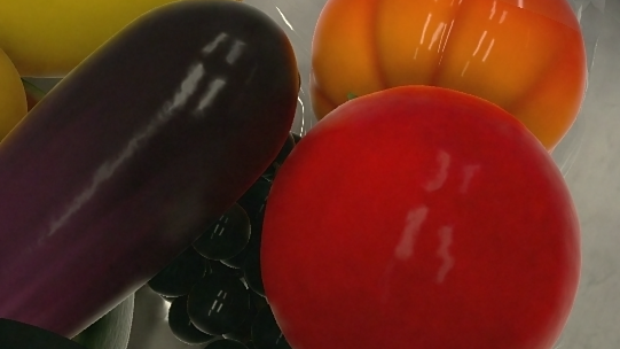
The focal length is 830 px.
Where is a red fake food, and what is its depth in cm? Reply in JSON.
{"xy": [366, 235], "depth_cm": 16.4}
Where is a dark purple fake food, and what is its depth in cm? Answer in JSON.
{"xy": [156, 167], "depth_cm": 16.7}
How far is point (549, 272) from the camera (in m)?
0.17
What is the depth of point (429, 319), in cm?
16.3
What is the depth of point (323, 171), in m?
0.17
